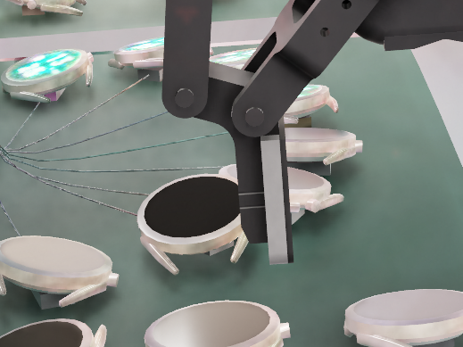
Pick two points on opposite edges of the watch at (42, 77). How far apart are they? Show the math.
Real size ≈ 4.8 cm
Endpoints: (2, 91), (91, 62)
Apparent size = √((91 - 2)² + (91 - 62)²) = 94 px
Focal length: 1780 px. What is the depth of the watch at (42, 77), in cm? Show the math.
Distance = focal length × real size / apparent size = 1780 × 4.8 / 94 = 90.9 cm
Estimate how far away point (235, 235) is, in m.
0.676
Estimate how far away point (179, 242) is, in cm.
67.3
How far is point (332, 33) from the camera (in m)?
0.453
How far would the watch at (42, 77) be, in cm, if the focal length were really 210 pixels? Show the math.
Distance = focal length × real size / apparent size = 210 × 4.8 / 94 = 10.7 cm
